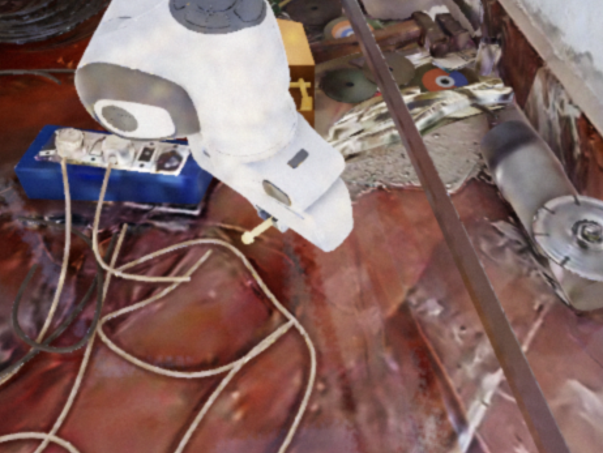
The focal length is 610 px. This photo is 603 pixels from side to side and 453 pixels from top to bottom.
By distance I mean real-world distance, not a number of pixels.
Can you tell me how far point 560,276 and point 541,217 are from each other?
7.1cm

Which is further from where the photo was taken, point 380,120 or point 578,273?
point 380,120

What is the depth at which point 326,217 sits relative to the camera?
1.811 ft

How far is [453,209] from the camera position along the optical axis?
41.2cm

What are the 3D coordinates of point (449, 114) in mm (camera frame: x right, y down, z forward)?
(227, -172, 935)

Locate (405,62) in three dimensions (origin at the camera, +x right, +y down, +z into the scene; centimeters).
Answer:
(17.2, -27.3, 100.5)

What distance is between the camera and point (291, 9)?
1.11 m

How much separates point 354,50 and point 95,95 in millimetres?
621

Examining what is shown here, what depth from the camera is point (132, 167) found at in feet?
2.57

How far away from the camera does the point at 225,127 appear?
49.5cm

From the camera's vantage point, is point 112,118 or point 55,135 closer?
point 112,118

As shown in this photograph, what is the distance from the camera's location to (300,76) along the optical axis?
95.8 centimetres

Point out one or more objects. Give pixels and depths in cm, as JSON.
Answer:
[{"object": "grinding disc", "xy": [342, 90], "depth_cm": 96.7}, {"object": "hammer", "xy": [406, 30], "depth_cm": 103.0}, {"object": "angle grinder", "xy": [586, 236], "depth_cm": 67.6}, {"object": "black cable coil", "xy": [71, 12], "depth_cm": 109.1}]

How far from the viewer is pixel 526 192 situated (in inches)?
30.07

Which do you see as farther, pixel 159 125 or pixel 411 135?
pixel 159 125

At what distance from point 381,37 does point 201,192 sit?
0.43 m

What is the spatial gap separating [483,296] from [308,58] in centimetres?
65.2

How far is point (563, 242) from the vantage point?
2.226 feet
